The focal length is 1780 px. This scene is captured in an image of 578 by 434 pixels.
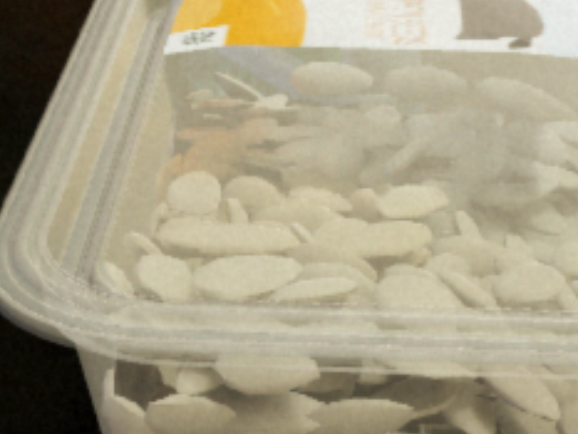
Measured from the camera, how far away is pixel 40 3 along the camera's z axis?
0.59 meters

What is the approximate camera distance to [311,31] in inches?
14.48

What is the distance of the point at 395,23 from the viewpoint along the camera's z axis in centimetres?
37.4

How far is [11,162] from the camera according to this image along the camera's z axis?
1.550 feet

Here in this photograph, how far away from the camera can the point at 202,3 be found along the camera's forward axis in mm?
389

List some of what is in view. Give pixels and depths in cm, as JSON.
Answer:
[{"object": "clear plastic container", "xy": [417, 162], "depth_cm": 31.5}]

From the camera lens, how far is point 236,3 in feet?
1.26
